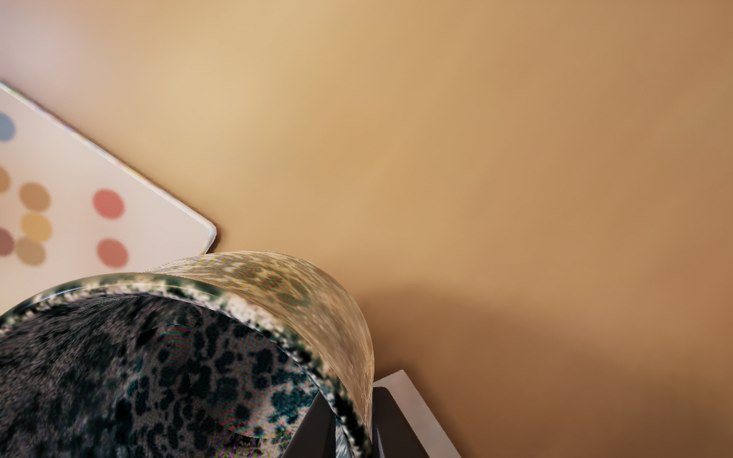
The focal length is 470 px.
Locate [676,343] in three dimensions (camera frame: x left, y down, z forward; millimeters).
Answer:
(-134, 50, 205)

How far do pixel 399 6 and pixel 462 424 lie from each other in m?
0.186

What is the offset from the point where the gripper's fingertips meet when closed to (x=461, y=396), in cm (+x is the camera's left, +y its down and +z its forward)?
(-4.5, 3.4, 10.5)

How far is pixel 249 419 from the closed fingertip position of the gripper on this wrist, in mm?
80

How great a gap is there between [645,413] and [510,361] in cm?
6.3

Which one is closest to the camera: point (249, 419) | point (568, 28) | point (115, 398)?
point (115, 398)

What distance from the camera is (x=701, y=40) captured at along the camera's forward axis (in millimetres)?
197

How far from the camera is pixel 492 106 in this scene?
20.3 centimetres

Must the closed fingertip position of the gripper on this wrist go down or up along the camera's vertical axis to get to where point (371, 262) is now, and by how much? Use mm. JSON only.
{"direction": "up", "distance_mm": 26}

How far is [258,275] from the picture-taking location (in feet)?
0.360

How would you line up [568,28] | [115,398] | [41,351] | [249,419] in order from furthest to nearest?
[568,28] → [249,419] → [115,398] → [41,351]

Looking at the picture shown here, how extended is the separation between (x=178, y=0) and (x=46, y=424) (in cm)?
17.5

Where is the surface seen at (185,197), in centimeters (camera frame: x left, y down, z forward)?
(8.2, -1.4, 21.3)

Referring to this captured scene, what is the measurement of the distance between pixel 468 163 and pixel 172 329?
13.5 centimetres

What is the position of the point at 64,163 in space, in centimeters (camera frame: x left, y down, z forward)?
(13.4, -2.9, 20.9)

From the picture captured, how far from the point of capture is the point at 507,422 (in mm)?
211

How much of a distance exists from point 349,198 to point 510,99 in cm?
8.1

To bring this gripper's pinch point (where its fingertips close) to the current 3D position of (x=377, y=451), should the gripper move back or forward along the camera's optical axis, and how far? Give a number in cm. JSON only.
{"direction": "back", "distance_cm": 2.0}

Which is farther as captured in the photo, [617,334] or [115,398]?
[617,334]

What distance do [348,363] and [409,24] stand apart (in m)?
0.153

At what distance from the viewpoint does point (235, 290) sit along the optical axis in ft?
0.301

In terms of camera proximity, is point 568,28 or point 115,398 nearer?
point 115,398

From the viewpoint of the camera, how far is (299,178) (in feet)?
0.687

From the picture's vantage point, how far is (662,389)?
20.7cm

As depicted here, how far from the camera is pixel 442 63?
0.666 ft

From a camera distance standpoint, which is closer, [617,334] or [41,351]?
[41,351]

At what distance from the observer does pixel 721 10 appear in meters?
0.196
